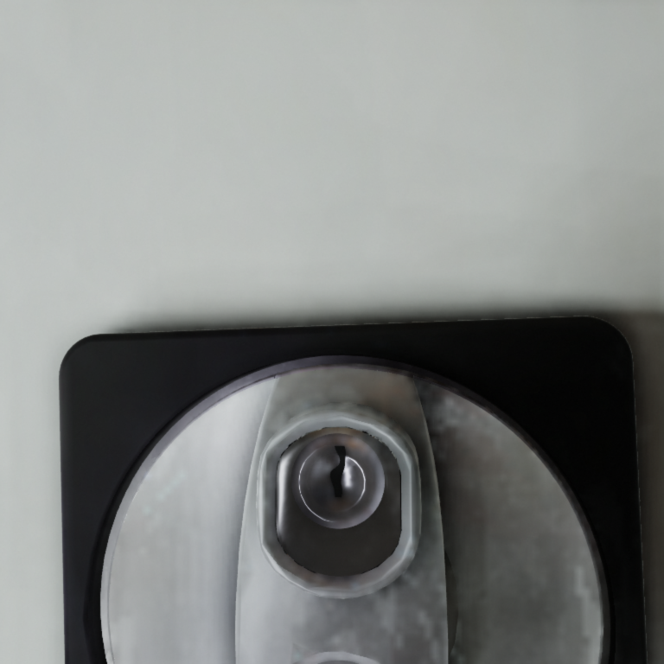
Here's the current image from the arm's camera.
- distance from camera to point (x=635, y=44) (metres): 0.099
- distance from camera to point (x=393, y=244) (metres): 0.102
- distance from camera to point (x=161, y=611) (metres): 0.101
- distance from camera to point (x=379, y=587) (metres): 0.082
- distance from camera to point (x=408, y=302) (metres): 0.101
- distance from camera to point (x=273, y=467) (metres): 0.085
